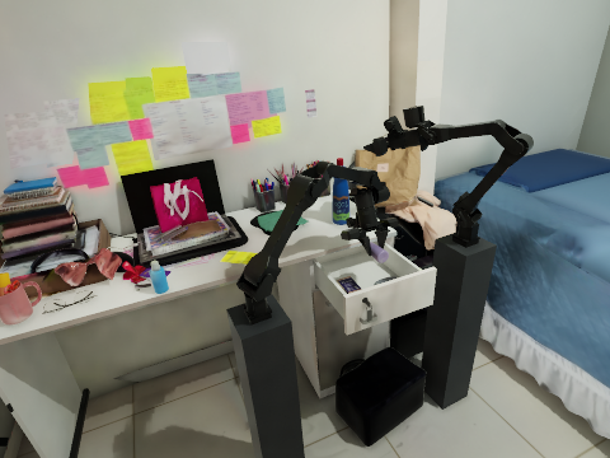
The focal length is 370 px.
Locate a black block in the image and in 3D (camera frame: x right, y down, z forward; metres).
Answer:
(362, 398), at (0.216, 0.640, 1.409)

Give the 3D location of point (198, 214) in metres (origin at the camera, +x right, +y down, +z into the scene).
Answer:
(-0.413, -0.056, 1.439)

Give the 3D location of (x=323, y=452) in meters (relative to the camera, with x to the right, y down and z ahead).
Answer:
(0.069, 0.859, 1.437)

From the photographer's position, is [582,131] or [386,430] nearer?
[386,430]

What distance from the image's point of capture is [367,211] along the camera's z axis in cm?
116.5

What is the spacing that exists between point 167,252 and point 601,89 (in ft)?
7.99

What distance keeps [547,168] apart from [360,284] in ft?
4.20

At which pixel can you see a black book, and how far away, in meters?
(54, 211), 1.260 meters

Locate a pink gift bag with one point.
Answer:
[181, 209]

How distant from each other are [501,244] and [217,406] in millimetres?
1416

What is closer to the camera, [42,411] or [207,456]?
[42,411]

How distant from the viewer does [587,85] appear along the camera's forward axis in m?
2.12

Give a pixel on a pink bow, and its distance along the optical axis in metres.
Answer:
(103, 260), 1.152 metres

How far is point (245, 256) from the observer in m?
1.30

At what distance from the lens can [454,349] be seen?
4.654 feet

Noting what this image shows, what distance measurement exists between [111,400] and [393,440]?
1.27m

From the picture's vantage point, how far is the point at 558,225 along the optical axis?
1.42 metres

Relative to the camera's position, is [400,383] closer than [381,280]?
No

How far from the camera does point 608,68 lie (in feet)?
6.73

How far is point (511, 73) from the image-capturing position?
1873 mm

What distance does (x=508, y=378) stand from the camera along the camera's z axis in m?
1.69
